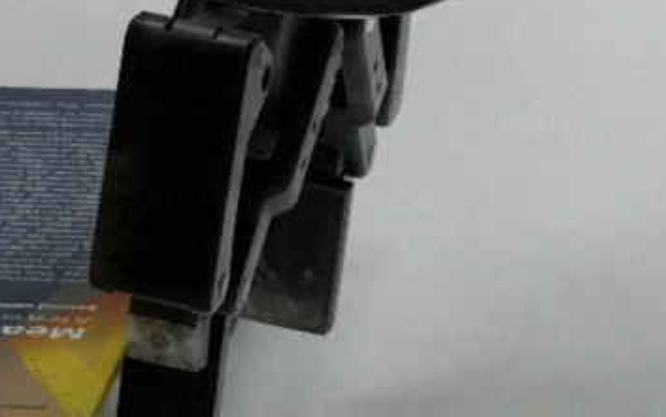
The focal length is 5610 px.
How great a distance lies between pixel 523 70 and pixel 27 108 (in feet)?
0.763

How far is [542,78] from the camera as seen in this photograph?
5.105 feet

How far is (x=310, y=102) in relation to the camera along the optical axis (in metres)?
1.188

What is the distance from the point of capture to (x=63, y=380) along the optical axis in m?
1.186

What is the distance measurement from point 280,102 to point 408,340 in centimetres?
17.3

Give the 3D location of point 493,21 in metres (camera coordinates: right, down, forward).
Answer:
(0.046, -0.054, 1.609)

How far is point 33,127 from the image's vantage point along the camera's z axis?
135.4cm

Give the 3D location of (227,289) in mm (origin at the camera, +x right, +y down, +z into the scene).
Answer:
(-22, 17, 1175)

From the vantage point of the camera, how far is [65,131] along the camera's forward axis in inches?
53.19

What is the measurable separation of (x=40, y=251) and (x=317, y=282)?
64 millimetres

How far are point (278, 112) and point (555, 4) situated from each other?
1.454ft

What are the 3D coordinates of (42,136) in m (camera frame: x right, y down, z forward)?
(-0.070, -0.017, 1.347)

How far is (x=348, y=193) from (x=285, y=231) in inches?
0.68

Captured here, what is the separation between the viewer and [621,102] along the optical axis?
1.534m

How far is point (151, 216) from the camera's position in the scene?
3.786 ft

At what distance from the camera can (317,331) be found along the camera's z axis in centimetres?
127.9

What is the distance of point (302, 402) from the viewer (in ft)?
4.296
